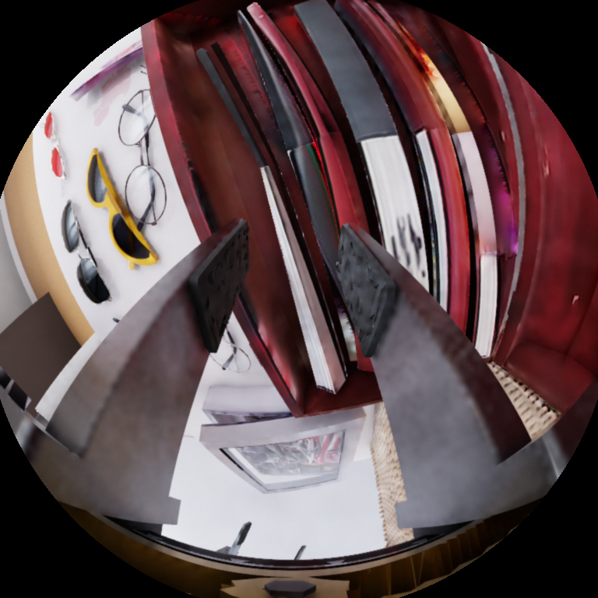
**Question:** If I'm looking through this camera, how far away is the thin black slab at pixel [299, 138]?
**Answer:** Around 108 millimeters.

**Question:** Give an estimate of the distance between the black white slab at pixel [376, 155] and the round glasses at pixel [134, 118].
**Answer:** 191 millimeters

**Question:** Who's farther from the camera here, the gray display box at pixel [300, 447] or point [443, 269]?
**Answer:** The gray display box at pixel [300, 447], it's more distant.

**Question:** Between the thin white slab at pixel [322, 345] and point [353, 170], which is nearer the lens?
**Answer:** Point [353, 170], I think.

